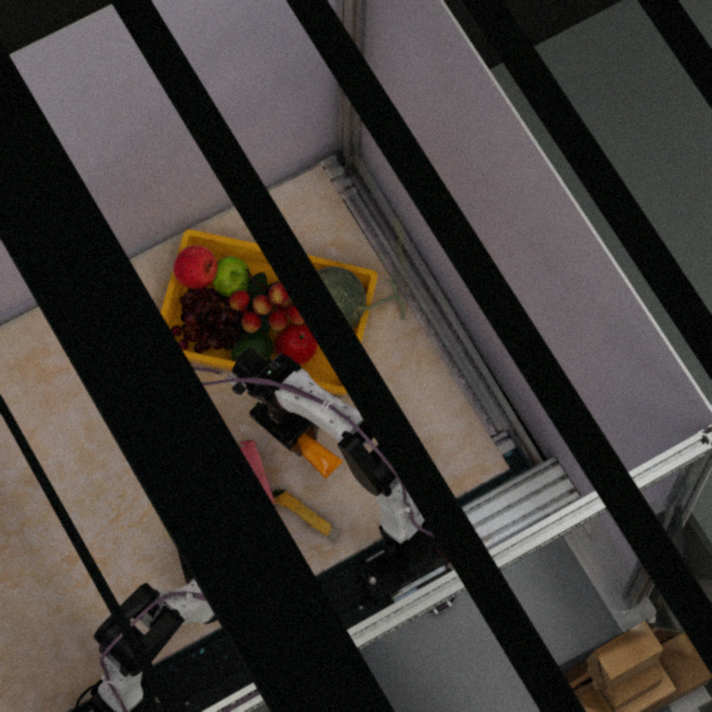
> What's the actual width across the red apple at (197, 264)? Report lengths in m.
around 0.08 meters
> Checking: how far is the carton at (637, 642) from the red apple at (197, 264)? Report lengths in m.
around 1.07 meters
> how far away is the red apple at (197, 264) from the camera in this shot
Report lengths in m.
around 4.57 meters
